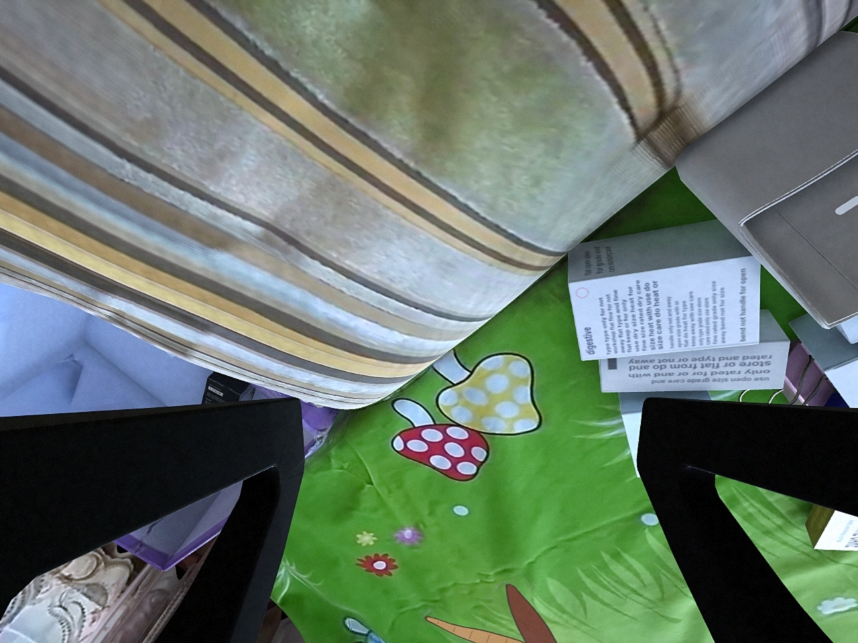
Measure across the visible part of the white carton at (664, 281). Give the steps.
True size: about 5.4 cm
Edge pixels: (659, 229), (671, 352)
Size in the image = sqrt((671 - 659)^2 + (352 - 229)^2) = 124 px
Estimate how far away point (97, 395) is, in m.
0.54
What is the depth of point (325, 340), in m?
0.21
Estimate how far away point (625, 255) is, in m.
0.20
